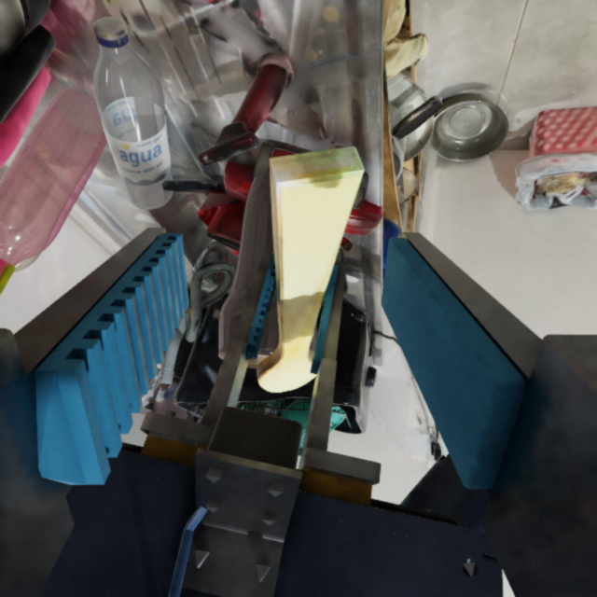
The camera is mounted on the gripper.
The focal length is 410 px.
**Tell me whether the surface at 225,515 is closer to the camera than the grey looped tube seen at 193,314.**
Yes

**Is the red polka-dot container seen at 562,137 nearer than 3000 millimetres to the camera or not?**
Yes

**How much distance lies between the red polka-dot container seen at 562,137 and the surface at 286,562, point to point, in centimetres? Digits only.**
153.8

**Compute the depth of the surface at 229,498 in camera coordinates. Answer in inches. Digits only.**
4.4

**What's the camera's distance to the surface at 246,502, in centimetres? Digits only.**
11.2

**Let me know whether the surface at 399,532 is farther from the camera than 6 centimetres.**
Yes

